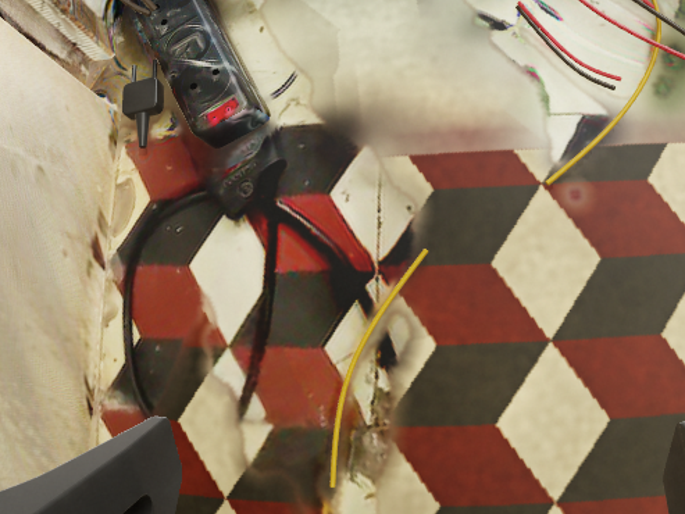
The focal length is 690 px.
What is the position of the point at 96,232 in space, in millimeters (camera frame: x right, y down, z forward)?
(-183, -16, 488)

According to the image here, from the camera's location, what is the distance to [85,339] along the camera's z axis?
18.50 inches

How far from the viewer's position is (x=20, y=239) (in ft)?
1.313

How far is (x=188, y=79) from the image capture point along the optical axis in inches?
18.84

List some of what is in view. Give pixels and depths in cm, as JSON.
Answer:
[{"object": "black power plug", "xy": [147, 95], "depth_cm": 50.3}, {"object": "black power strip", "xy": [175, 40], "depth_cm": 49.2}]

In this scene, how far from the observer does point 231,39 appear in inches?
19.96

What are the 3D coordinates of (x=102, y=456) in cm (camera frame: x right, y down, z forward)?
(-3.6, 3.0, 9.6)

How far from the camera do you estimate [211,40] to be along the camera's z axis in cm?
48.4

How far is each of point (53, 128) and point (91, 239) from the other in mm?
87

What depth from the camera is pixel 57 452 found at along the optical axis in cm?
43.4

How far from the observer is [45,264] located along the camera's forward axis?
1.395 ft

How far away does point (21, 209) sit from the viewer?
1.319 ft
